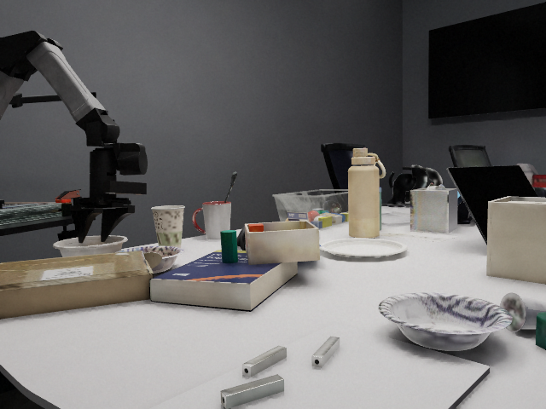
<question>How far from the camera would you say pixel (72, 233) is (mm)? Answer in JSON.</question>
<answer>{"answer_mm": 1311}</answer>
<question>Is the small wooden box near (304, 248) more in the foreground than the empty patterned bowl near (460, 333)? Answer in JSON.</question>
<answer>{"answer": false}</answer>
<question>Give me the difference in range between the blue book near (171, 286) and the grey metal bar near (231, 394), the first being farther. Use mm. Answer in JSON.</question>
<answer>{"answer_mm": 324}</answer>
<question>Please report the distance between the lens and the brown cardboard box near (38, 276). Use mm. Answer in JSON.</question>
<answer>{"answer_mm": 716}</answer>
